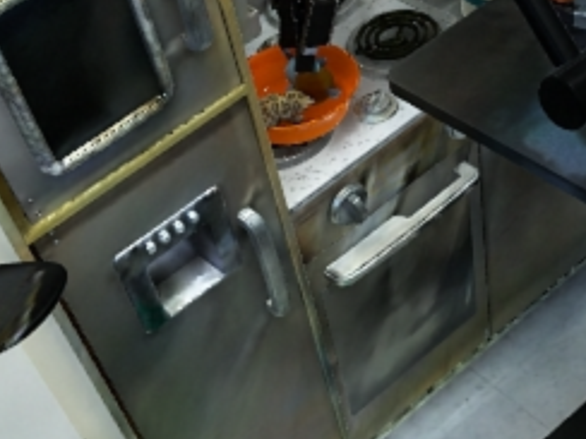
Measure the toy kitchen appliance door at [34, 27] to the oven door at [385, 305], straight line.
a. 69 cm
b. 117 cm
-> a.
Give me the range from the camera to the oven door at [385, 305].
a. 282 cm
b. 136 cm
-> b.
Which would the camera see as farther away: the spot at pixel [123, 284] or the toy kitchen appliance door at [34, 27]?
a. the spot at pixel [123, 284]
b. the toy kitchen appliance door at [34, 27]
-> a.
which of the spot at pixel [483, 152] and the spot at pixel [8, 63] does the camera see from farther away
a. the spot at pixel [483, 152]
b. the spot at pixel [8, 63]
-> a.
